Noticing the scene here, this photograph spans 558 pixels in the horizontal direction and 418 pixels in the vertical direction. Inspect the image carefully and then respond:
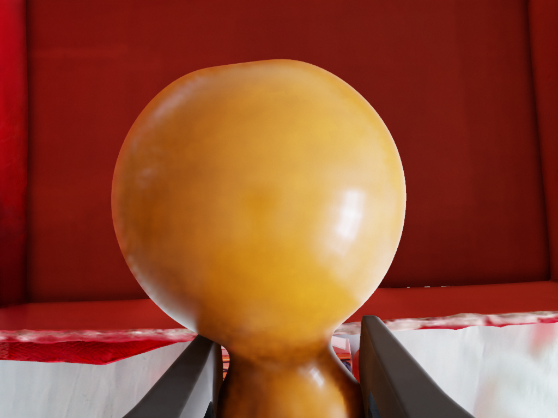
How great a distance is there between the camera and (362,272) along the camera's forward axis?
0.085 meters

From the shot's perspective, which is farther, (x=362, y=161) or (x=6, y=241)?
(x=6, y=241)

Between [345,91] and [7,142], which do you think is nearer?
[345,91]

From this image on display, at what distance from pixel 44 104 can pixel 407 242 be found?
209mm

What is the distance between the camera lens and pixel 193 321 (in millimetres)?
88

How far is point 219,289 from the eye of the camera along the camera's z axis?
8.0cm

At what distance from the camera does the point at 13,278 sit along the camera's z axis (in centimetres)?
28.2

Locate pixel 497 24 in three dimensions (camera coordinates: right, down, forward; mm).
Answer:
(112, -95, 282)

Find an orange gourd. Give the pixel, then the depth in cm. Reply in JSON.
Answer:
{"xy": [308, 187], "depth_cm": 7.7}

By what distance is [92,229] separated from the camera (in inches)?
11.53

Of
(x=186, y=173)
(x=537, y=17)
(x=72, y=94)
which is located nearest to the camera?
(x=186, y=173)

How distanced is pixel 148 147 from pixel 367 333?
2.06 inches

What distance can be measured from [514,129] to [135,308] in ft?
0.670

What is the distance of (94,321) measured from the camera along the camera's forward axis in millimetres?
201

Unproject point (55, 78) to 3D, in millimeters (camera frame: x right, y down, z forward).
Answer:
(-123, -72, 301)

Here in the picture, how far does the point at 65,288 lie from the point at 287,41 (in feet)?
0.580

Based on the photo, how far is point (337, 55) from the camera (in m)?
0.287

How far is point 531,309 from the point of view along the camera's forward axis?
17.5 cm
